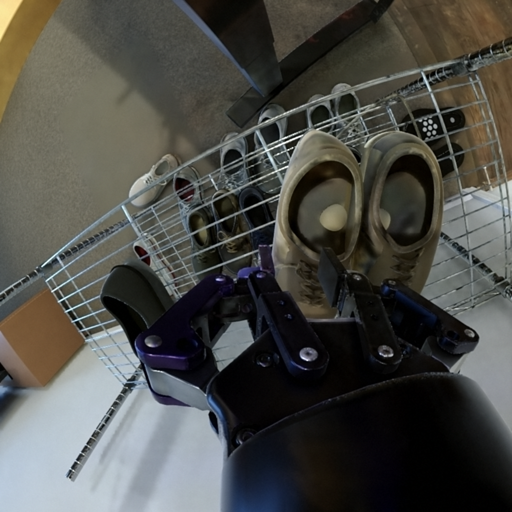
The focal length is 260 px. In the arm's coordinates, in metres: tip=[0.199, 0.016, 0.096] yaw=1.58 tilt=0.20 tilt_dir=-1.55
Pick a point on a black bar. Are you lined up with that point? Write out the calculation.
Black bar: pixel (383, 7)
Going straight down, the gripper lands at: (297, 209)
Gap right in the image ≈ 0.096 m
Gap up in the image ≈ 0.284 m
Image right, in the arm's axes = (cos(yaw), sin(yaw)) = (cos(1.58), sin(1.58)) = (-0.009, 1.000)
Image up, in the arm's axes = (-sin(yaw), cos(yaw)) = (-1.000, -0.009)
Move = gap right · image right + gap up · image up = 0.096 · (-0.009, 1.000) + 0.284 · (-1.000, -0.009) = (-0.285, 0.093) m
Target = tip + move = (0.199, 0.016) + (-0.285, 0.093) = (-0.086, 0.109) m
Distance to move = √((-0.285)² + 0.093²) = 0.300 m
Lined up (within 0.02 m)? 0.300 ≥ 0.02, so no
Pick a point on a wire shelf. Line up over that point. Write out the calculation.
Wire shelf: pixel (480, 58)
Going straight down, the gripper lands at: (297, 209)
Gap right in the image ≈ 0.218 m
Gap up in the image ≈ 0.234 m
Image right, in the arm's axes = (cos(yaw), sin(yaw)) = (cos(1.58), sin(1.58)) = (-0.009, 1.000)
Image up, in the arm's axes = (-sin(yaw), cos(yaw)) = (-1.000, -0.009)
Move = gap right · image right + gap up · image up = 0.218 · (-0.009, 1.000) + 0.234 · (-1.000, -0.009) = (-0.236, 0.216) m
Target = tip + move = (0.199, 0.016) + (-0.236, 0.216) = (-0.037, 0.232) m
Distance to move = √((-0.236)² + 0.216²) = 0.320 m
Already lined up (within 0.02 m)? 0.320 ≥ 0.02, so no
